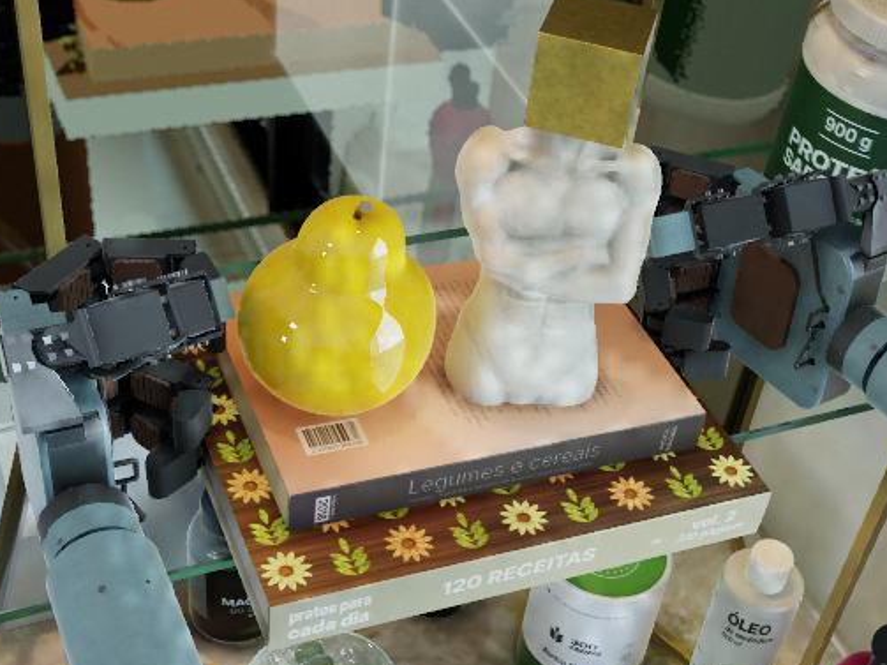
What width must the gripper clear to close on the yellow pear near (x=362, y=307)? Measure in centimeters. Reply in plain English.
9.4 centimeters or so.

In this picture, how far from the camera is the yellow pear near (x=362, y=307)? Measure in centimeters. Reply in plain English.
65.4 centimeters.

